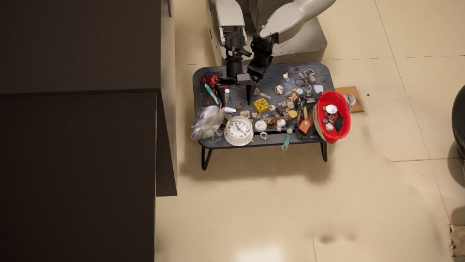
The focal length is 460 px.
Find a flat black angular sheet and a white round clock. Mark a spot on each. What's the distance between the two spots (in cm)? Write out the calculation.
Flat black angular sheet: at (339, 122), depth ≈ 183.2 cm
White round clock: at (239, 135), depth ≈ 176.2 cm
Difference in the image plane ≈ 40.6 cm
Depth difference = 183.2 - 176.2 = 7.0 cm
Distance = sqrt(difference in the image plane^2 + depth difference^2) = sqrt(40.6^2 + 7.0^2) = 41.2 cm
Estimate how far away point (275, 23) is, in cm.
161.7
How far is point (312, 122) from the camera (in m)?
1.835
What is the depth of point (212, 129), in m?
1.781
